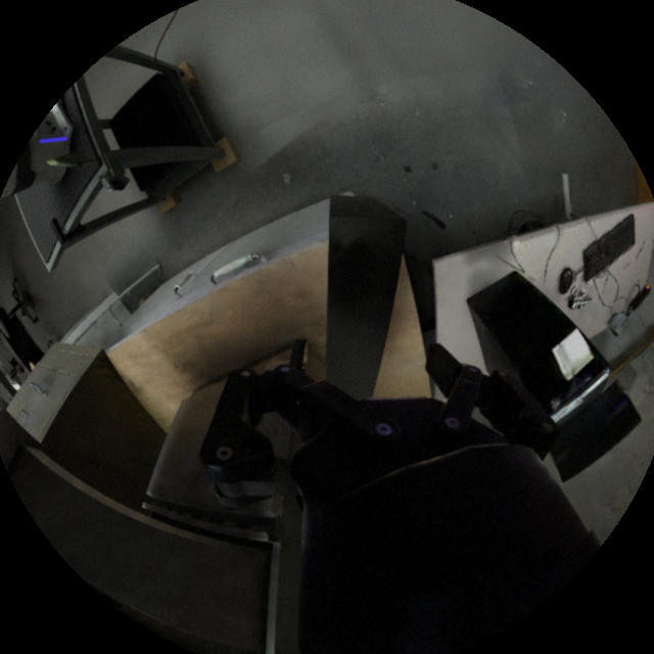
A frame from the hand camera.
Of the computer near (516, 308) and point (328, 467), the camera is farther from the computer near (516, 308).
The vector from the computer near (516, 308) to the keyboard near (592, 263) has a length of 22 inches.
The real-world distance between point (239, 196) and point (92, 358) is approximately 39 inches.
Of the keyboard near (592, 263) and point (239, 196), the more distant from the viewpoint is point (239, 196).
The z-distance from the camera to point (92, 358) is 18 inches.
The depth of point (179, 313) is 17 inches.
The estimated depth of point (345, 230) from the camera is 7 inches.
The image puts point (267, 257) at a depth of 20 inches.
